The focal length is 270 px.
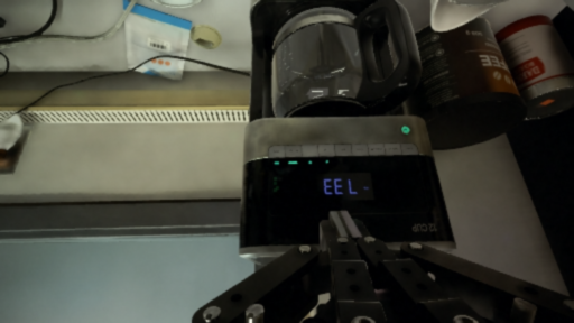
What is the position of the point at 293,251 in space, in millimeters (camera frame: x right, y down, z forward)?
(3, 39, 119)

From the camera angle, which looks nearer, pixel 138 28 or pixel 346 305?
pixel 346 305

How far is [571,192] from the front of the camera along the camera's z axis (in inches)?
17.34

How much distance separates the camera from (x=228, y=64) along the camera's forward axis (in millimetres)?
704

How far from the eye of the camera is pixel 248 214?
0.812 ft

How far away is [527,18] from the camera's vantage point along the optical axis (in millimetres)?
440

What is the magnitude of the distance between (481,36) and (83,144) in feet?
2.761

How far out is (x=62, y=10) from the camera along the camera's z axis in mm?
554

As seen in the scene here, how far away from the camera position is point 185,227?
23.09 inches

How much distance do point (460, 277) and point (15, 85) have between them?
1035 millimetres

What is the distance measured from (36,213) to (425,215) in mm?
737

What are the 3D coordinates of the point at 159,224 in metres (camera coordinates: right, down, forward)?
(-0.268, 0.133, 0.574)

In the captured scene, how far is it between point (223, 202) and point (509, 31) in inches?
23.94

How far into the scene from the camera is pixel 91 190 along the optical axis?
2.011ft

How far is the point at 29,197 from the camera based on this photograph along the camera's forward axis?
0.602 meters

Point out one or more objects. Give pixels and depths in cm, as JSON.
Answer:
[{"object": "glass coffee pot", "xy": [311, 54], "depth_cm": 32.5}]

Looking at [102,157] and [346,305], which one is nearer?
[346,305]

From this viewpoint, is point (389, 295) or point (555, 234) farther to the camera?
point (555, 234)
